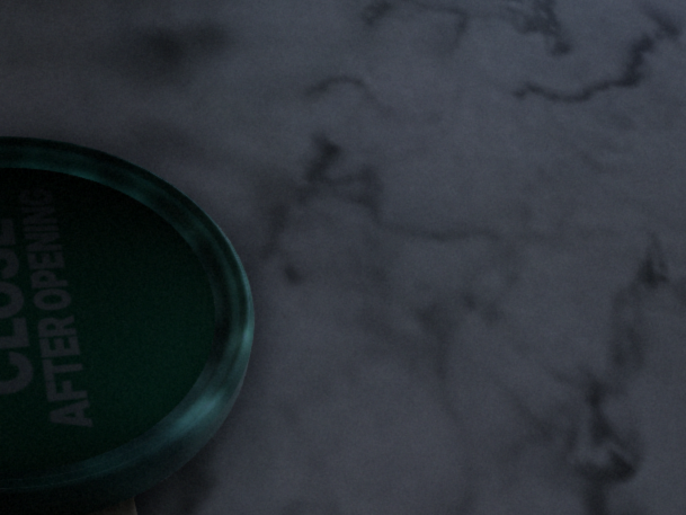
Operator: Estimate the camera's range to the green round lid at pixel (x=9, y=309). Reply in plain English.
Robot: I'd estimate 17 centimeters.
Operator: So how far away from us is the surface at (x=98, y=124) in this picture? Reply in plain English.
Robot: It's about 22 centimeters away.
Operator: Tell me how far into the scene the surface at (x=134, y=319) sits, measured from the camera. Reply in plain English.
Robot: Approximately 18 centimeters.
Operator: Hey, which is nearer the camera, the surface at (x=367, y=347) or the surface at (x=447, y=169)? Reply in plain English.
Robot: Should be the surface at (x=367, y=347).
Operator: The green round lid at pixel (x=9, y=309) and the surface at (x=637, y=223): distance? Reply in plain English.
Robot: Approximately 16 centimeters.
